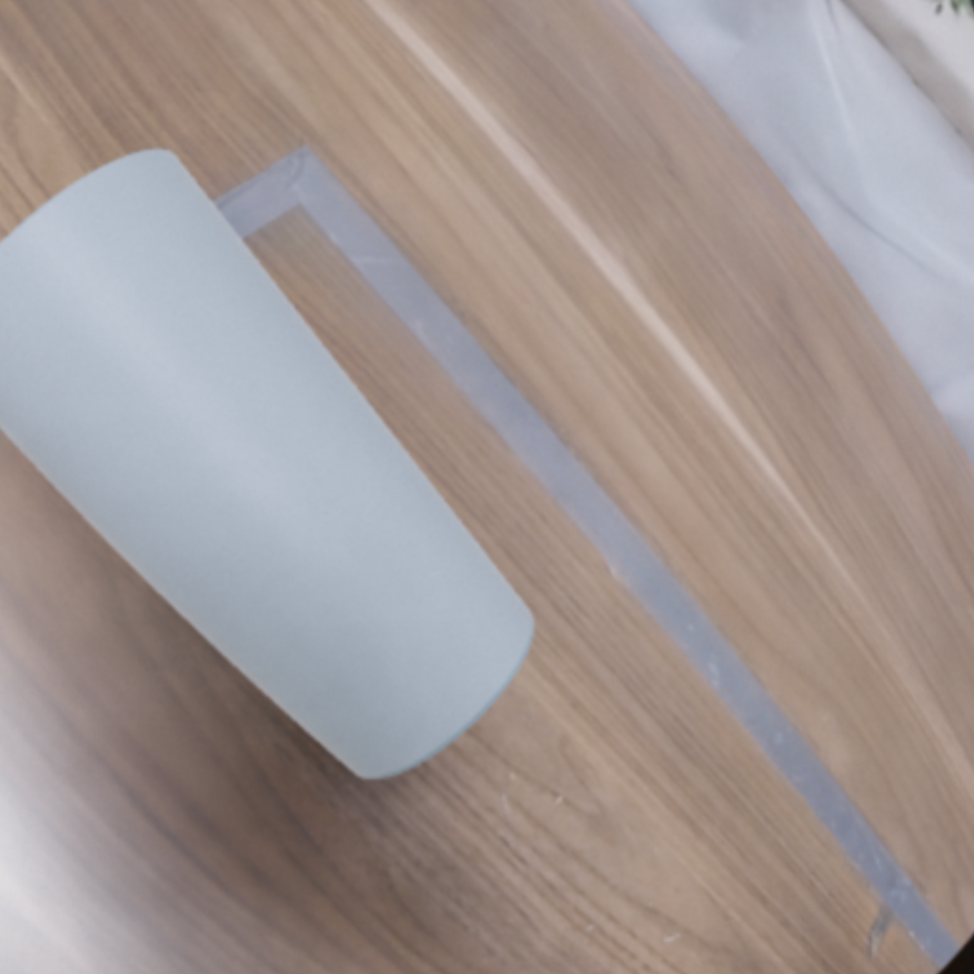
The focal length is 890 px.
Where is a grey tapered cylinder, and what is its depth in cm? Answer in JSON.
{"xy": [378, 660], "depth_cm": 22.0}
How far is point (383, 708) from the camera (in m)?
0.223
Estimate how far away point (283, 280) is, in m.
0.313
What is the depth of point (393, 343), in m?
0.328
